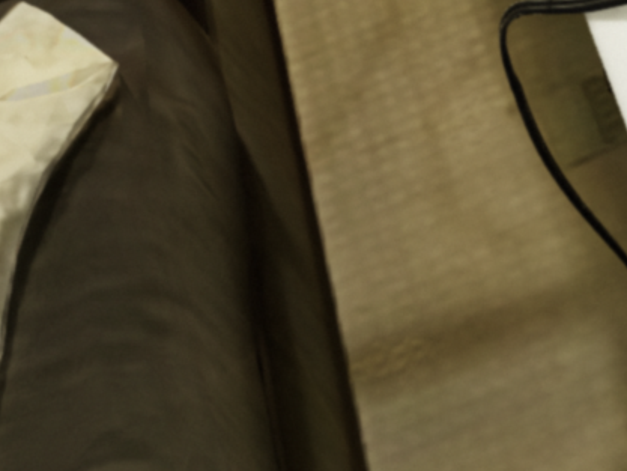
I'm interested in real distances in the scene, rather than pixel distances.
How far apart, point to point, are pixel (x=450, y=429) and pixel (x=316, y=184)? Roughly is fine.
31 centimetres
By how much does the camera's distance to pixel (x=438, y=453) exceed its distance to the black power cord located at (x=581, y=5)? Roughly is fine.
79 centimetres
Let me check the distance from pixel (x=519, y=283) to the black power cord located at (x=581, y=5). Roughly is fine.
85 centimetres
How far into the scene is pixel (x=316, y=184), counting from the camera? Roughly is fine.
156 centimetres
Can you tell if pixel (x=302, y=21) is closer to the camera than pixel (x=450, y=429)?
no
